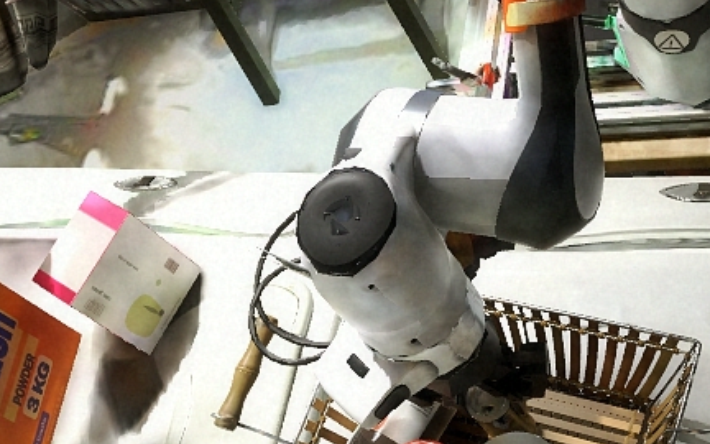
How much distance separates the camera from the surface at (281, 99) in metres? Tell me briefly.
Approximately 2.67 meters.
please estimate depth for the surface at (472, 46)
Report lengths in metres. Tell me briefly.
Depth: 1.54 meters.
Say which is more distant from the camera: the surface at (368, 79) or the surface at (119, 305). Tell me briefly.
The surface at (368, 79) is farther.
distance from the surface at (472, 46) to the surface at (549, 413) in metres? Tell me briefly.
roughly 0.58 meters
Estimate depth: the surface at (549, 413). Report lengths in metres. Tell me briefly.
1.11 meters from the camera.
